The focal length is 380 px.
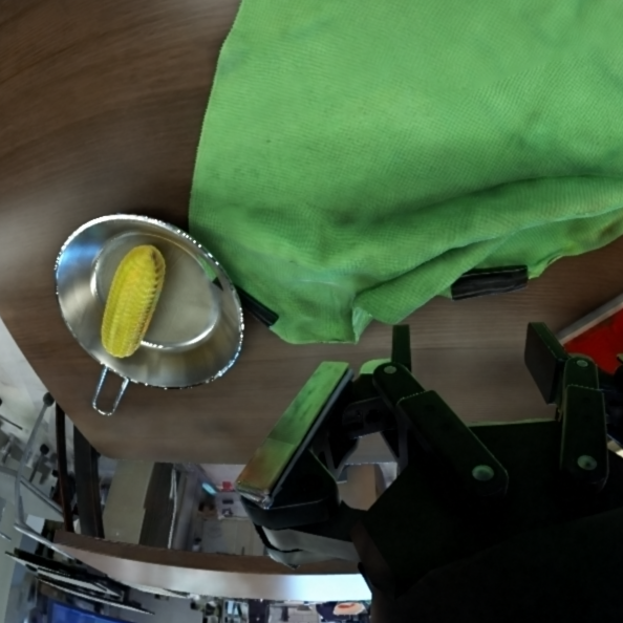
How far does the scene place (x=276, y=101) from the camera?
0.168m

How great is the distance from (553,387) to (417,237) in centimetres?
9.3

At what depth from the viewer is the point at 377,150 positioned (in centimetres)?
17.9

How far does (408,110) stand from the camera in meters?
0.164

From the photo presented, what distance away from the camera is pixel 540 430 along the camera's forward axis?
85 mm

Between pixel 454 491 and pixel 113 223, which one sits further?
pixel 113 223

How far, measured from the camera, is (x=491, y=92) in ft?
0.491

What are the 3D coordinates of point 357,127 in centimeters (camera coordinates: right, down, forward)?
(1.8, -9.2, 17.3)

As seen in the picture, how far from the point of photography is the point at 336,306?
239 millimetres

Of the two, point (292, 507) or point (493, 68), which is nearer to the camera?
point (292, 507)

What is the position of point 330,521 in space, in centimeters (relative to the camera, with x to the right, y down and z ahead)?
(0.3, 4.9, 8.0)

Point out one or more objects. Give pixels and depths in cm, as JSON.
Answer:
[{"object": "green cloth", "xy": [325, 169], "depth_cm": 18.8}, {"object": "yellow corn toy", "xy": [126, 313], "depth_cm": 21.1}]

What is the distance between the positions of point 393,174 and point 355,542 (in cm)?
17.1

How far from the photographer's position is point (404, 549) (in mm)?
62

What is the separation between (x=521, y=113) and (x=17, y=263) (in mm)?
341

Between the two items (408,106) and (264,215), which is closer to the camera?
(408,106)

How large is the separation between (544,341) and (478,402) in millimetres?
185

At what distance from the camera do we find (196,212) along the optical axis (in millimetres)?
207
